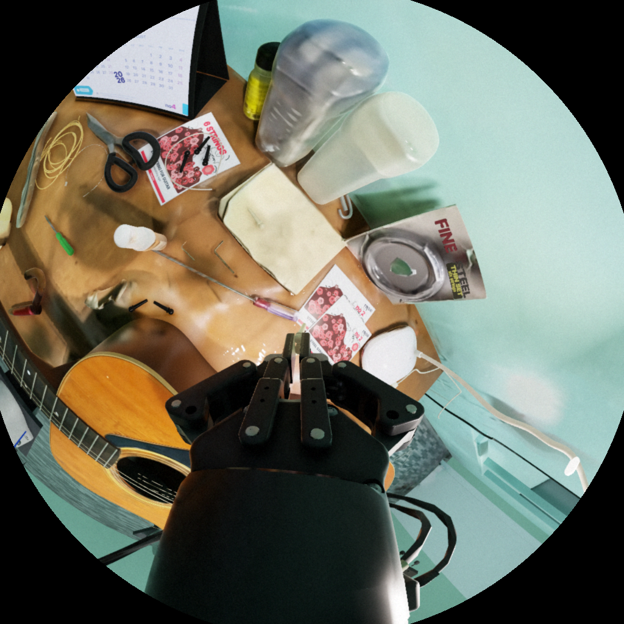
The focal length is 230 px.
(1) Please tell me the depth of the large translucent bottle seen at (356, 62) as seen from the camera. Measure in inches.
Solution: Roughly 2.8 in from the viewpoint.
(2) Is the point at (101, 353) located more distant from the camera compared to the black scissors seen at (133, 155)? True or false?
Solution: False
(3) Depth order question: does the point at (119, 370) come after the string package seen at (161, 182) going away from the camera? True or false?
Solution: False
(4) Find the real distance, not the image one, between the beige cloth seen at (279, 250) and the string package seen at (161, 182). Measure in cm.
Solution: That's roughly 17.2 cm.
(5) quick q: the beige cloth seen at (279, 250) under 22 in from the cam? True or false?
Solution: True
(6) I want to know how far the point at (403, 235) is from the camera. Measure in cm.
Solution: Close to 21.1 cm.
